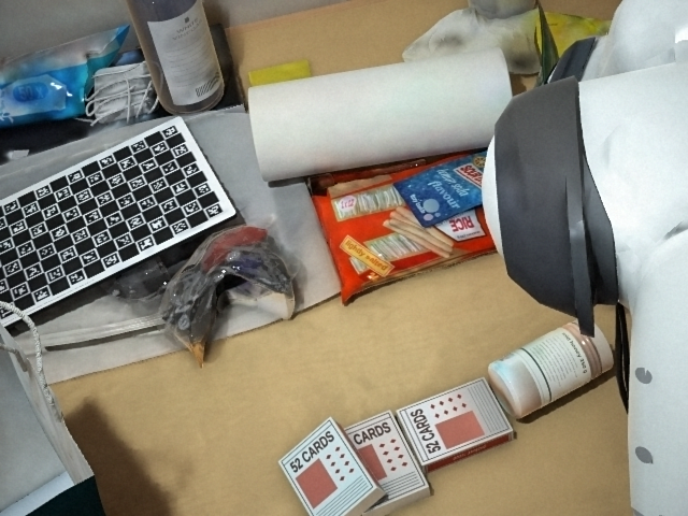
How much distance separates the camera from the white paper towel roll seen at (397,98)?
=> 1.28 meters
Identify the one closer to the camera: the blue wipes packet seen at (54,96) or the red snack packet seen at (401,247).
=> the red snack packet
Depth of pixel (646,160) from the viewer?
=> 0.49 meters
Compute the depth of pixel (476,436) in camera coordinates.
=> 1.09 meters
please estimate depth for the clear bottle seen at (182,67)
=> 1.36 meters
